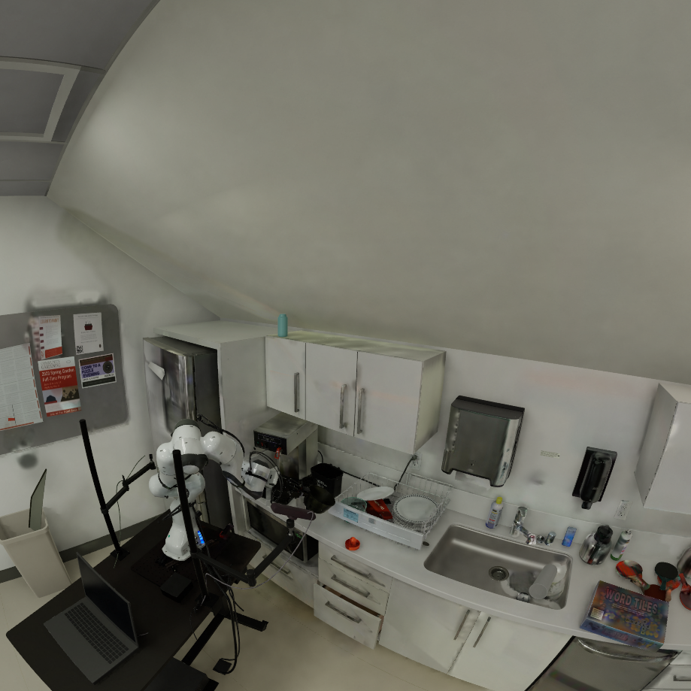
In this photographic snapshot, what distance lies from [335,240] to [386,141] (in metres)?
0.508

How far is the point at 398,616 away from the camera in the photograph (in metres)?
1.371

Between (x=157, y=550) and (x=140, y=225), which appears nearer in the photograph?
(x=157, y=550)

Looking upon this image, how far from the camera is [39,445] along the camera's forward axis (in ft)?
5.374

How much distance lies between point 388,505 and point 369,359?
913mm

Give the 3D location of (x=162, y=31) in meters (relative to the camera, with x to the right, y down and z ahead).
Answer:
(-0.411, -0.720, 0.466)

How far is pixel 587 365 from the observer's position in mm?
1287

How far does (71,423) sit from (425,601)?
2479 mm

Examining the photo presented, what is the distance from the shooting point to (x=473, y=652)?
3.688 ft

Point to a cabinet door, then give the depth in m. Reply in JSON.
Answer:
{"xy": [278, 365], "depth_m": 2.017}

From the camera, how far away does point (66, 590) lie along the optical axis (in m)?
0.836

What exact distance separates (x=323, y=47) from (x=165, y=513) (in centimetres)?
206.7

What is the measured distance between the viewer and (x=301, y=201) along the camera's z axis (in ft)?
3.314

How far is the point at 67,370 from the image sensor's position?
5.894 feet

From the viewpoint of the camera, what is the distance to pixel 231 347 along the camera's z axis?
1.864 metres

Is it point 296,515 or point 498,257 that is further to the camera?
point 296,515

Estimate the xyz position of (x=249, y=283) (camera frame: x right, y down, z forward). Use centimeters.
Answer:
(-53.7, -34.9, 184.2)

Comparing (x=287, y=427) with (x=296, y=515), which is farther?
(x=287, y=427)
